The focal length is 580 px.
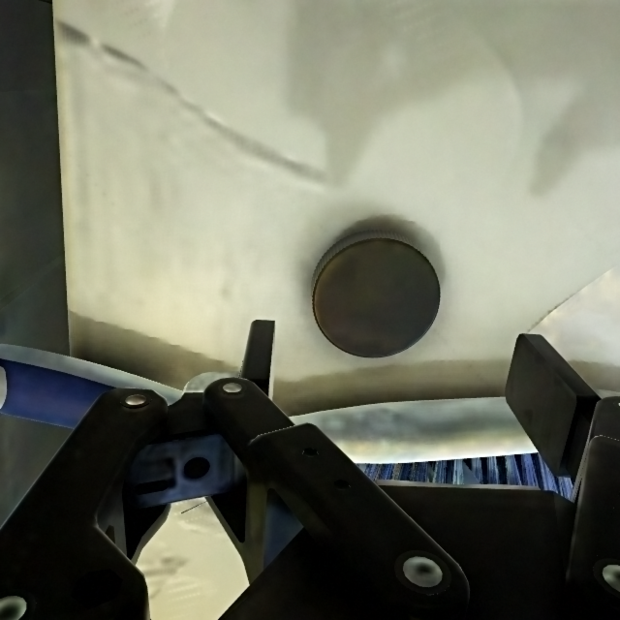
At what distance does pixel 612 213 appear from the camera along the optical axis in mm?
229

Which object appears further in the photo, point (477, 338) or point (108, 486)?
point (477, 338)

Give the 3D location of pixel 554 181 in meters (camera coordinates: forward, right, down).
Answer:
(0.224, 0.094, -0.049)

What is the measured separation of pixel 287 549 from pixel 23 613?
0.116ft

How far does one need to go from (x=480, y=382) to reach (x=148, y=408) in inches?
7.24

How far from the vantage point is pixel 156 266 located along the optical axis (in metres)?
0.23

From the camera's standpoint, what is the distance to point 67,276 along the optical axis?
23.6 cm

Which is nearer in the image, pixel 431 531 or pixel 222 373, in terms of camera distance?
pixel 431 531

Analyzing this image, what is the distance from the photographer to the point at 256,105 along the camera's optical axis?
210 mm

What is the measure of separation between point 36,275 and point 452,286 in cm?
32.4

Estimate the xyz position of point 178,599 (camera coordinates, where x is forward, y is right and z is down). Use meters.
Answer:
(0.301, -0.068, 0.149)

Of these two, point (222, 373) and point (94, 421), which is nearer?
point (94, 421)

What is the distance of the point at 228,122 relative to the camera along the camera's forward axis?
0.697 ft

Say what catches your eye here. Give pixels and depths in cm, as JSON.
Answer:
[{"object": "dark round cap", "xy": [369, 292], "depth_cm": 22.7}]

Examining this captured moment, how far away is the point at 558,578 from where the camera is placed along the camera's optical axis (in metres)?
0.08

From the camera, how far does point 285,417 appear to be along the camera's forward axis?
0.11 m

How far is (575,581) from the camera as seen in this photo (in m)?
0.07

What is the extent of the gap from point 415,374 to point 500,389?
0.131 feet
